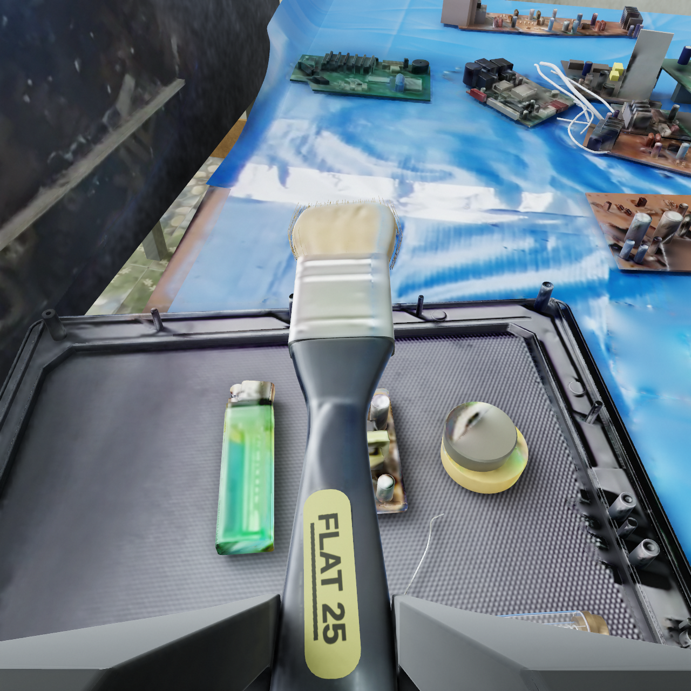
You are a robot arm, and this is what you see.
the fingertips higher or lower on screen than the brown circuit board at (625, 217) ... lower
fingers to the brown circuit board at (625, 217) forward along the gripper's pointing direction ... 30.8 cm
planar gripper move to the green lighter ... left by 4.6 cm, up by 0.6 cm
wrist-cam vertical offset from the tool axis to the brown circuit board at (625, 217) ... up by 13.7 cm
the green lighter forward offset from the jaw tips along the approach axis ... 15.4 cm
